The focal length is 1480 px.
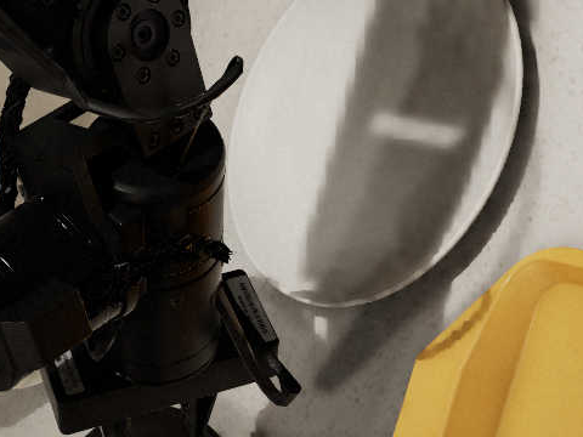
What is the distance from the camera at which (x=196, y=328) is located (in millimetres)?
626

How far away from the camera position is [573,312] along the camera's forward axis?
671mm

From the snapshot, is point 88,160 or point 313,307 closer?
point 88,160

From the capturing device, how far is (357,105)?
2.626 ft

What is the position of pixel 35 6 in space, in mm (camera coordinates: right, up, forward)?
(-90, 75, 520)

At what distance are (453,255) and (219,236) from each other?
0.562 ft

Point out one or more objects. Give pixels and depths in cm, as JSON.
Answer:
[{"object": "white plate", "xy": [355, 98], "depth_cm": 80.3}]

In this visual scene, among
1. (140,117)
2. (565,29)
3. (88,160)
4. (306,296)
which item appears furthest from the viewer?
(306,296)

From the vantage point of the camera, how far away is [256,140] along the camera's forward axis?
33.10 inches

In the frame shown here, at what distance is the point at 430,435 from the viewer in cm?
67.7

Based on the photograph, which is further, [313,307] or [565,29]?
[313,307]

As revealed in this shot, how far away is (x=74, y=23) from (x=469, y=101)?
0.899 feet

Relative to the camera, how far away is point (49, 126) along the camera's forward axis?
22.49 inches

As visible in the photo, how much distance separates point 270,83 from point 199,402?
21.0 cm

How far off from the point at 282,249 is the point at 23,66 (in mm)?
277

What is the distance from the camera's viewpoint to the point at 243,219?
82.2cm

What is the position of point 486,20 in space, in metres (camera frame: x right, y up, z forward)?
(0.098, 0.100, 0.745)

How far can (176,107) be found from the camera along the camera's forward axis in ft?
1.726
